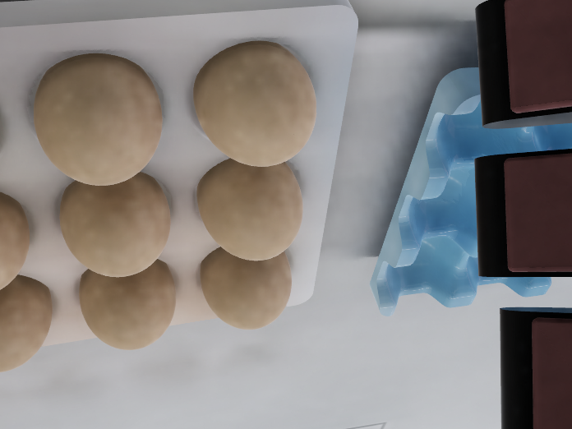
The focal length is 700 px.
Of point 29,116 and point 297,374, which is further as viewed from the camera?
point 297,374

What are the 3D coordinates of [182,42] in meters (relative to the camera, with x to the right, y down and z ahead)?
(-0.033, -0.055, 0.227)

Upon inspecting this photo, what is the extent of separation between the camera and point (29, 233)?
0.875 feet

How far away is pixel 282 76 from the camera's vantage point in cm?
22.9

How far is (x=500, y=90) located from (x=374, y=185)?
19.9 cm

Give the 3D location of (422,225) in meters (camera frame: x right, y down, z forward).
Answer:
(0.066, 0.005, 0.342)

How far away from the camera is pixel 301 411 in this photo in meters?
0.513

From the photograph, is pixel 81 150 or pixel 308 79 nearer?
pixel 81 150

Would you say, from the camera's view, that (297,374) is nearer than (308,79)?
No

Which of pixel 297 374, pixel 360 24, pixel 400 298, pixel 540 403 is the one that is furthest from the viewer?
pixel 297 374

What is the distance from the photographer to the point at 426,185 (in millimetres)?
299

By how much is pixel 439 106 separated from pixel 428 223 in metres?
0.081

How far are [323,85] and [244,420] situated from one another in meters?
0.317

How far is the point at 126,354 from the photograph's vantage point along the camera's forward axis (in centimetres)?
40.3

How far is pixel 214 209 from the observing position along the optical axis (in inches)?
10.58

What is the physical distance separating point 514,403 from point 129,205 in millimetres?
157

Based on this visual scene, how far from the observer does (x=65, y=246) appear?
0.284m

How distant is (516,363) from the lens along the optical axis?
0.142 metres

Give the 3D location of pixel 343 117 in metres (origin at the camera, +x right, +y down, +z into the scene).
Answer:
(0.025, -0.043, 0.307)

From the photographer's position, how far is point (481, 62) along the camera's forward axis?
0.151 metres

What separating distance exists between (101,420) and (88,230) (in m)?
0.242

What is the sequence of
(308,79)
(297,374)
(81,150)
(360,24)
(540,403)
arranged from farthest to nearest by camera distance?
1. (297,374)
2. (360,24)
3. (308,79)
4. (81,150)
5. (540,403)

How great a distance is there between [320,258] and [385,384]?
17.6 cm
